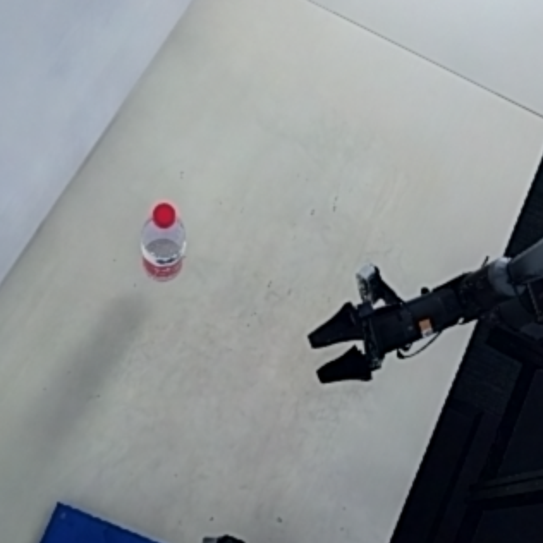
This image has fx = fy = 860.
1. Quick sanity check: the water bottle at (157, 267) more than 0.5m out from the camera?
[A] No
[B] Yes
B
2. Could you estimate how far the surface at (11, 494) is from the camera?
[A] 0.72m
[B] 2.19m
[C] 0.42m
[D] 1.26m
D
3. hey which is further back, the surface at (358, 40) or the surface at (267, 392)
[A] the surface at (358, 40)
[B] the surface at (267, 392)
A
4. Which is the far one, the surface at (244, 268) or the surface at (330, 341)?
[A] the surface at (244, 268)
[B] the surface at (330, 341)
A
5. Give the depth of the surface at (267, 67) relative to the camera.
[A] 0.27m
[B] 0.85m
[C] 1.51m
[D] 0.47m
C
